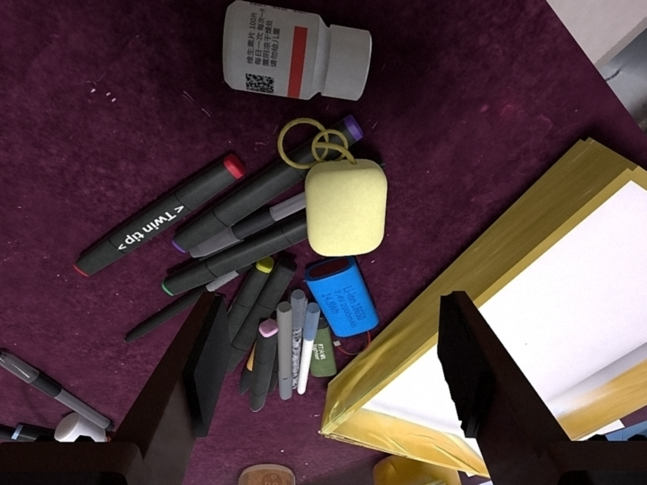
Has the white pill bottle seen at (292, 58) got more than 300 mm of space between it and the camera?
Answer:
No
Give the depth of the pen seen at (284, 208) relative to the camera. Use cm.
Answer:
Around 24.7 cm
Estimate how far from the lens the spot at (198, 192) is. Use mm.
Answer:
Around 233 mm
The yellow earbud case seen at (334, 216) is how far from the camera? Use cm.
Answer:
Around 22.1 cm
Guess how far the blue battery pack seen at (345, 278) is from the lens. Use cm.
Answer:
Around 27.5 cm
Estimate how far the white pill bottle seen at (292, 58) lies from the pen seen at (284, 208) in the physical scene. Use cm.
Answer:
Around 9.8 cm
